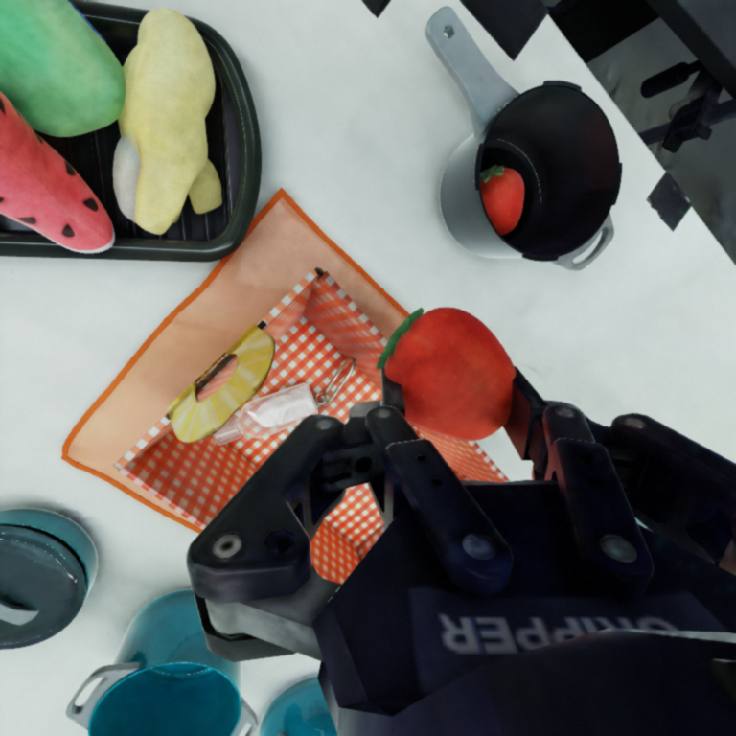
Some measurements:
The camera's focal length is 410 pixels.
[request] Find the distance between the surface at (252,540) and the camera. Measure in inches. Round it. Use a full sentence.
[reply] The surface at (252,540) has a depth from the camera of 3 inches.
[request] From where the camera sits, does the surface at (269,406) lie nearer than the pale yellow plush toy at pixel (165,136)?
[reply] no
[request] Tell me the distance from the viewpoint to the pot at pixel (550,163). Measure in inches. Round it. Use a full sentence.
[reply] Looking through the camera, the pot at pixel (550,163) is about 14 inches away.
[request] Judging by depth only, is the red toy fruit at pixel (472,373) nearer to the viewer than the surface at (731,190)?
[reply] yes
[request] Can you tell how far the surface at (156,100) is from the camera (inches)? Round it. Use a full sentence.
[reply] Measured from the camera, the surface at (156,100) is 9 inches away.
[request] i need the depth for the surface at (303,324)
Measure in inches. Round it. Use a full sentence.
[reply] The photo places the surface at (303,324) at a depth of 14 inches.
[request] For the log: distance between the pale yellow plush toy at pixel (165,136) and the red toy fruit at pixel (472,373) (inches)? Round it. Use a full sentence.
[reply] A string stretched from the pale yellow plush toy at pixel (165,136) to the red toy fruit at pixel (472,373) would measure 9 inches.
